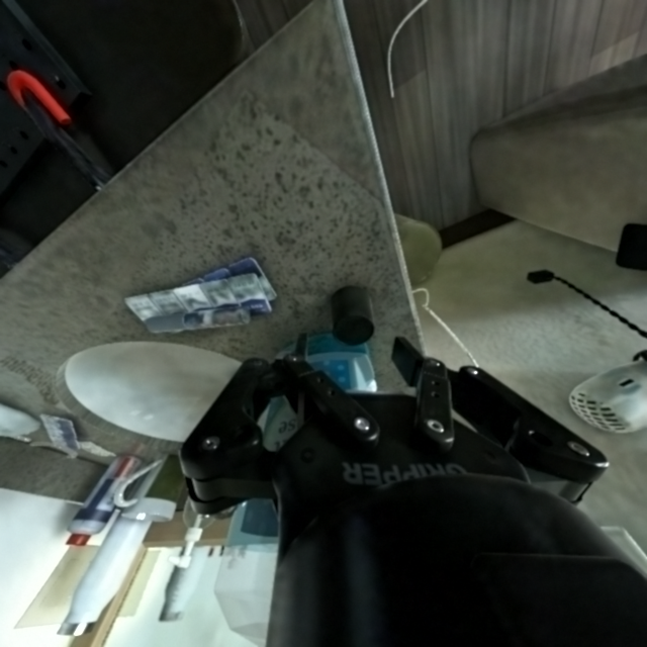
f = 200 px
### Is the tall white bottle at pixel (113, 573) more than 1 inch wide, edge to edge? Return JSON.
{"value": true}

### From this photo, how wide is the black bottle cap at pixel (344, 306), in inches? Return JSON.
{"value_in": 1.5}

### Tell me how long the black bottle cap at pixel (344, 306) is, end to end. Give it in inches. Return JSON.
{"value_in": 2.4}

